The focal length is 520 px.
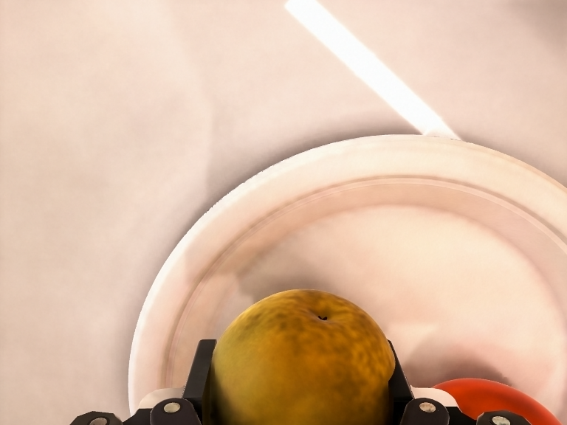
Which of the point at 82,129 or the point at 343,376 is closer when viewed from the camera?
the point at 343,376

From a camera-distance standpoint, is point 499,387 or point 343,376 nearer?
point 343,376

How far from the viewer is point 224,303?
0.739 ft

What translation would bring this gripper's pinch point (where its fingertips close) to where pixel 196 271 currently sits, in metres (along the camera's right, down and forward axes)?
(-0.038, -0.031, 0.010)

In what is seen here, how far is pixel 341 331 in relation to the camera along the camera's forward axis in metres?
0.158

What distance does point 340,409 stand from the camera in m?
0.148

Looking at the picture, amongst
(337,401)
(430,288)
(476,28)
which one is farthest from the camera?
(430,288)

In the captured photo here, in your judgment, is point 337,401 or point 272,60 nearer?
point 337,401

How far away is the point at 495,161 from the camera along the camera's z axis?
191 millimetres

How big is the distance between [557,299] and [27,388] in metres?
0.241

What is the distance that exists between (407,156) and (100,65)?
12.4 centimetres

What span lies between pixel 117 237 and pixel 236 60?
9.0 centimetres

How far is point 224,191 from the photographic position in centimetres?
21.8

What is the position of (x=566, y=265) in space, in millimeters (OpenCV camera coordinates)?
(113, 21, 208)

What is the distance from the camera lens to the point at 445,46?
202mm

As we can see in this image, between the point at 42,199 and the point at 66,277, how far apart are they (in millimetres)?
35

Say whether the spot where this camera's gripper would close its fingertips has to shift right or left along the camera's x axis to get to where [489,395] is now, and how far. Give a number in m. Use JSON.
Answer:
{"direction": "right", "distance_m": 0.073}

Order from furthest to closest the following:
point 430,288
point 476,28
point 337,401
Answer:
point 430,288 → point 476,28 → point 337,401

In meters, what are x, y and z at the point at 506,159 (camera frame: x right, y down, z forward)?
(0.082, -0.020, 0.192)

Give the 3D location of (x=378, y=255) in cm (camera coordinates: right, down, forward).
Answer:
(4.0, 1.8, 21.9)

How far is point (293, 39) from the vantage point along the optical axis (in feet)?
0.663

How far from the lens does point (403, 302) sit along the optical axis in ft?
0.737

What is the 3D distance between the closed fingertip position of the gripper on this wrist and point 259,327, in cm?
4.0

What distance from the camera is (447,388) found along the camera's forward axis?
0.206 metres

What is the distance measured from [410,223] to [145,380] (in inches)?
5.00

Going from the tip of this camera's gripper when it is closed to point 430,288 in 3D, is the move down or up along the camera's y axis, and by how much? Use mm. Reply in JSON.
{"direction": "up", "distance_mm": 21}
